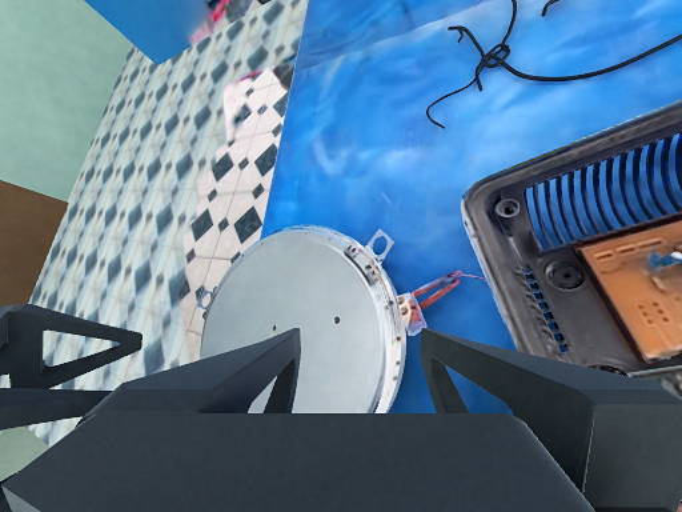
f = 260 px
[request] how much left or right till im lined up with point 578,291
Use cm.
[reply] Something like 13.2 cm to the right.
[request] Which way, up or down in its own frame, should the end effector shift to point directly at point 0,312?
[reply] You'd move down.
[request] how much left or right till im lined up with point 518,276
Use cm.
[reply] Something like 8.7 cm to the right.
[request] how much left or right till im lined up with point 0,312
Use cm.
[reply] Something like 24.0 cm to the left.
